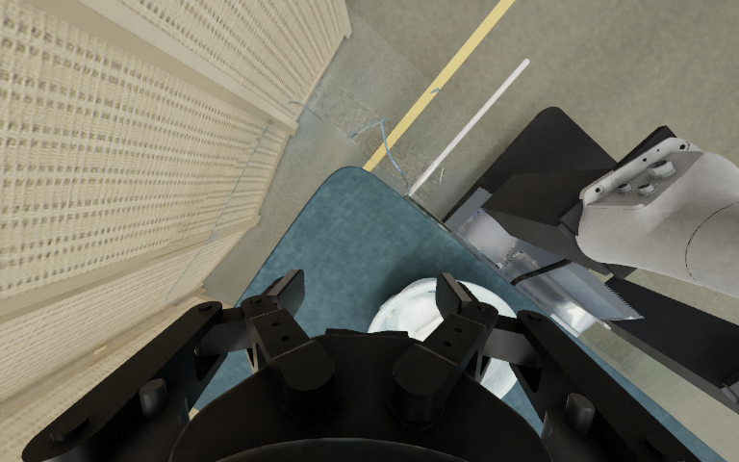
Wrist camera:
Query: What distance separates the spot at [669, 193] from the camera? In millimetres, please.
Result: 307
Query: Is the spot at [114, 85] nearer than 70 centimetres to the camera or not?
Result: yes
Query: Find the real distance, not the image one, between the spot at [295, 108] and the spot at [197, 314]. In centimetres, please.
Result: 111.7
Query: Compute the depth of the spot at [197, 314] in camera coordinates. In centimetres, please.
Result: 9.0
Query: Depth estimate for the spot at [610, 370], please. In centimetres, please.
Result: 46.5
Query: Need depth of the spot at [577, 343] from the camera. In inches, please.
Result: 18.0
